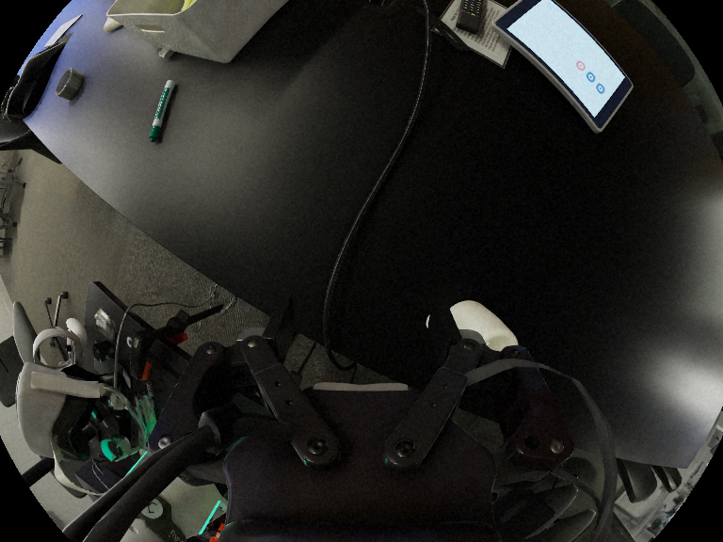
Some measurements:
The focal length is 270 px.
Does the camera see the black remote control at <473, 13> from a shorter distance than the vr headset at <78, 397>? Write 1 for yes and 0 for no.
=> 0
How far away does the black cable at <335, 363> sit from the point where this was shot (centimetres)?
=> 38.3 centimeters
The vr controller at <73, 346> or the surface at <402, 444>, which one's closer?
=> The surface at <402, 444>
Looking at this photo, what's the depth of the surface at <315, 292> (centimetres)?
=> 37.2 centimeters
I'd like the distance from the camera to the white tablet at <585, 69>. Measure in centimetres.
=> 27.4 centimeters
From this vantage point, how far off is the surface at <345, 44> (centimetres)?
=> 33.5 centimeters
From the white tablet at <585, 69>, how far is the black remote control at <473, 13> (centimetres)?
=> 22.4 centimeters
